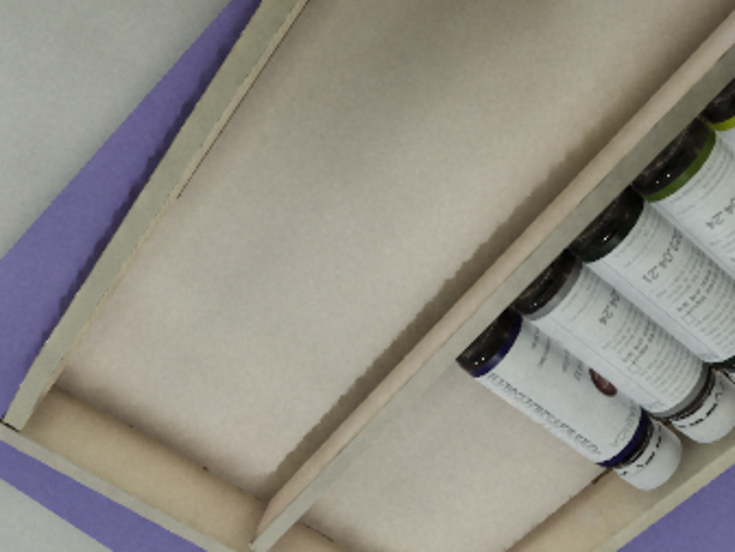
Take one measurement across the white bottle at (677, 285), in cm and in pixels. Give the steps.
True span ~ 2.3 cm
Edges: (650, 316), (706, 254)
Apparent span = sqrt((706 - 650)**2 + (316 - 254)**2) = 84 px
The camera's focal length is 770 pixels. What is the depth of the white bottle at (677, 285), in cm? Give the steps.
Depth = focal length * true span / apparent span = 770 * 2.3 / 84 = 21.1 cm
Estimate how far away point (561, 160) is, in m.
0.216
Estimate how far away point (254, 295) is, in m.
0.239
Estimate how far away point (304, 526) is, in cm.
28.6
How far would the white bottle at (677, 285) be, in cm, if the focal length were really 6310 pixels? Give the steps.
Depth = focal length * true span / apparent span = 6310 * 2.3 / 84 = 172.8 cm
